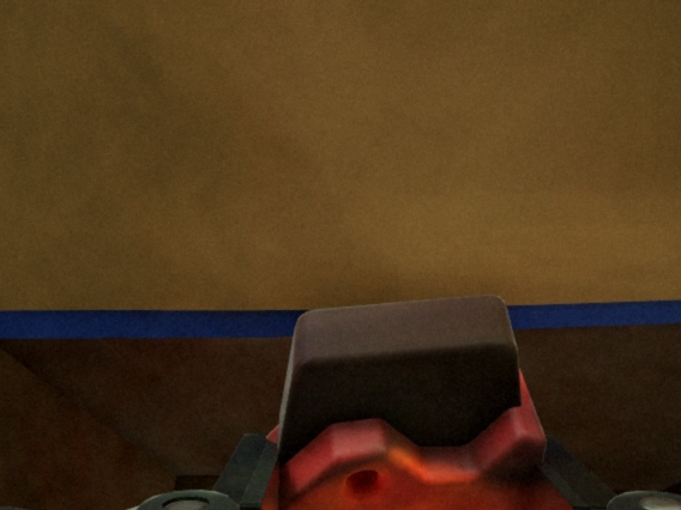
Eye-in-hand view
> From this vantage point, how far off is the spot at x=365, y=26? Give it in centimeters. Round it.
The depth is 15 cm.
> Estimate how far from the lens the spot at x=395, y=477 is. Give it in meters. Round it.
The depth is 0.11 m.
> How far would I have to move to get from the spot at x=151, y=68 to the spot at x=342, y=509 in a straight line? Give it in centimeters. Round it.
I get 9 cm.
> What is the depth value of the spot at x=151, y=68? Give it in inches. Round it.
About 6 in.
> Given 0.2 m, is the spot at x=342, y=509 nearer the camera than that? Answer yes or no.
Yes.
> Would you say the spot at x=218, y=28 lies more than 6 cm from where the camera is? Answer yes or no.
Yes.
